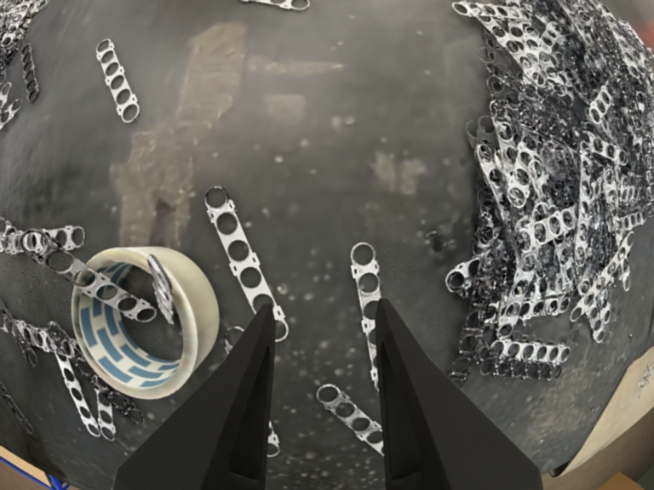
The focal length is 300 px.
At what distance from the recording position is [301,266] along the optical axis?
20.1cm

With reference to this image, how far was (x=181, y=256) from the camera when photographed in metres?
0.185

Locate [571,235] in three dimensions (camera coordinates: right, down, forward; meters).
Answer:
(0.210, -0.008, 0.195)

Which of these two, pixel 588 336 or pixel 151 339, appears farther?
pixel 588 336

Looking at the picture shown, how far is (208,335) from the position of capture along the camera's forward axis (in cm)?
16.8

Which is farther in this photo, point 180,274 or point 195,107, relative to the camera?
point 195,107

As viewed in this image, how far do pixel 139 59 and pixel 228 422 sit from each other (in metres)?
0.277

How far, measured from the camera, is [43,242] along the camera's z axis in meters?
0.176

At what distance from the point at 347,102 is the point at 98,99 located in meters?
0.216

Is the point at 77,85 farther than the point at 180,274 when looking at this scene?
Yes

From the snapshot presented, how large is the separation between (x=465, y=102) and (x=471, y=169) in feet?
0.198

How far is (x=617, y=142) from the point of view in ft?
0.647

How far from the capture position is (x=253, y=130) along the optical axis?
7.77 inches

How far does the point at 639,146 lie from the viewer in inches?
7.82

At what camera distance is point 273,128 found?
19.9 cm

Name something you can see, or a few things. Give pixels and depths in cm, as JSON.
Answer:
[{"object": "strip", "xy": [361, 270], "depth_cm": 20.2}, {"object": "tape roll", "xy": [106, 333], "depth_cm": 16.3}]

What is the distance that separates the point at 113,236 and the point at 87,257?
0.109ft

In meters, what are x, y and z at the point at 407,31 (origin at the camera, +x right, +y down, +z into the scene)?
(0.070, -0.187, 0.208)
